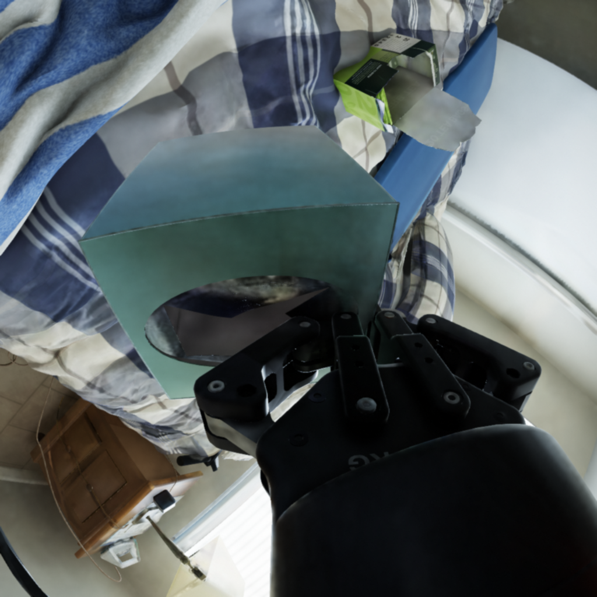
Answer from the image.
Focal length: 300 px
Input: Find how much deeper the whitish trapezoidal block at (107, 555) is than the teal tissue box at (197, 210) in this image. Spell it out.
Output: Seven hundred four millimetres
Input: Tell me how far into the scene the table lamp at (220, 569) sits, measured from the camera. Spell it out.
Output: Seven hundred seventy millimetres
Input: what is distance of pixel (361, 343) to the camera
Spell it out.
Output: One hundred one millimetres
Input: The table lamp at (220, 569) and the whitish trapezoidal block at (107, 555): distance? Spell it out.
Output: Five hundred seventy-eight millimetres
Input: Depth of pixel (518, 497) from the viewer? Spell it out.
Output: Twenty-eight millimetres
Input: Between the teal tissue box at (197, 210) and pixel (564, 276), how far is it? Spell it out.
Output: One thousand seven hundred seven millimetres
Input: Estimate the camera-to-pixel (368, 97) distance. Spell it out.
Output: Two hundred ninety-eight millimetres
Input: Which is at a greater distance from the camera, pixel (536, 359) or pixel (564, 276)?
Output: Pixel (536, 359)
